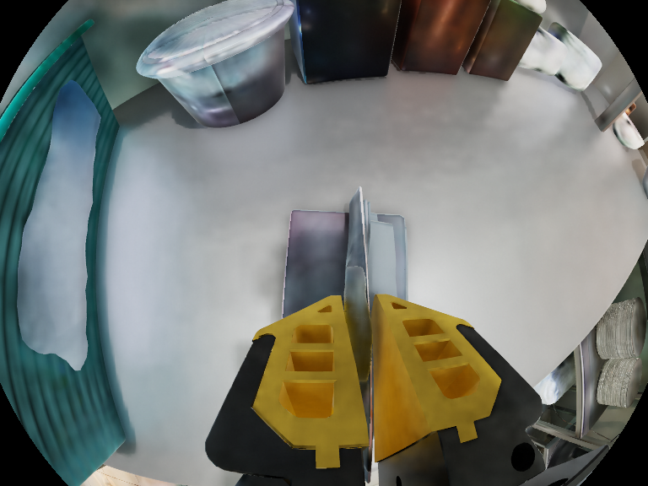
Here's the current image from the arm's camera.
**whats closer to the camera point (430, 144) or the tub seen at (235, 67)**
tub seen at (235, 67)

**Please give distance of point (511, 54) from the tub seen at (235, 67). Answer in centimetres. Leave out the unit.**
33.9

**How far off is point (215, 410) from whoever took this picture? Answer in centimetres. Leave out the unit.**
12.8

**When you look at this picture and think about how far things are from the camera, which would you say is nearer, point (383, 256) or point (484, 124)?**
point (383, 256)

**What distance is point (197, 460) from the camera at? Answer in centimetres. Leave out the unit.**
11.3

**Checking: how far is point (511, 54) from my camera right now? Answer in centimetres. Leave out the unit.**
18.2

